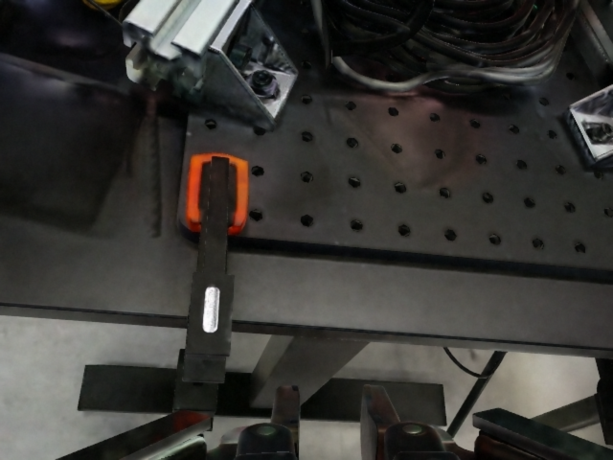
**What side-to-side motion aligns the claw with point (575, 417)?**
Roughly 7 inches right for point (575, 417).

**What side-to-side motion aligns the claw with point (100, 261)?**
Roughly 4 inches left for point (100, 261).

**Is the black orange clamp at (214, 295) left or right of the robot hand?**
Hmm, left.

